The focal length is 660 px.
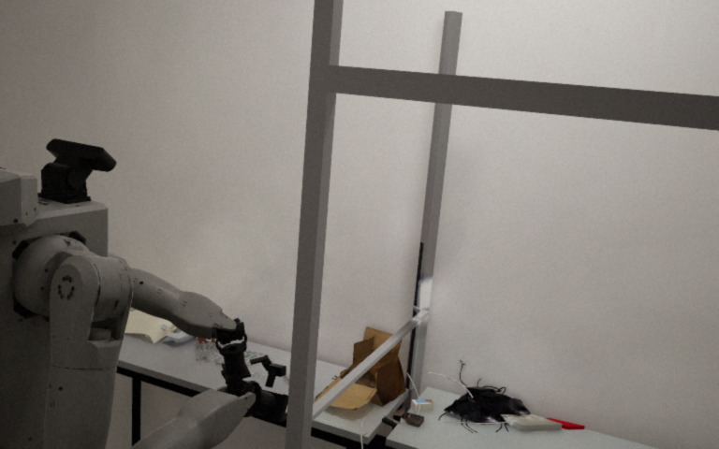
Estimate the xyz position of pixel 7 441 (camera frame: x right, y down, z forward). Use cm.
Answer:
(-67.8, 41.7, 127.4)

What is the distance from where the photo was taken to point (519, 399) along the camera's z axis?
214.6 cm

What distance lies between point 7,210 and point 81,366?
0.978 ft

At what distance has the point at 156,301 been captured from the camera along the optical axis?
5.863 feet

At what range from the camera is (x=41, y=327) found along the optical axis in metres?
1.293

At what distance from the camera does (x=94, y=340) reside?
1191mm

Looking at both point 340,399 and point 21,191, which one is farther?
point 340,399

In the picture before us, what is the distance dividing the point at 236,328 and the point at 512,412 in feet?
3.050

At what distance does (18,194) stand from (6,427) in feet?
1.523

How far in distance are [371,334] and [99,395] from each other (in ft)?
4.080

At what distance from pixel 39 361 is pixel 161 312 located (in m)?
0.503

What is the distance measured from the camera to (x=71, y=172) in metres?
1.350

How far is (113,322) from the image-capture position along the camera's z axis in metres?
1.268

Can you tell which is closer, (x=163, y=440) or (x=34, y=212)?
(x=34, y=212)

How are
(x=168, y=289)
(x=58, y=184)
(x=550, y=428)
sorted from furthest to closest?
(x=550, y=428), (x=168, y=289), (x=58, y=184)

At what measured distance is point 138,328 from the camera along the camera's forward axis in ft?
8.233

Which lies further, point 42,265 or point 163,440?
point 163,440

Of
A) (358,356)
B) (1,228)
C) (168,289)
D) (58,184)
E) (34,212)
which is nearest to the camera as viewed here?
(1,228)

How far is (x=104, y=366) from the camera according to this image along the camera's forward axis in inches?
46.79

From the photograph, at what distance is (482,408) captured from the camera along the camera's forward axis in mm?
2103

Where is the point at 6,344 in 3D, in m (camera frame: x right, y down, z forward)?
(-0.659, 0.224, 1.235)

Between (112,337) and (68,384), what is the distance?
131 mm

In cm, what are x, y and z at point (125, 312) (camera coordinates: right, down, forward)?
(-43.5, 16.5, 123.2)
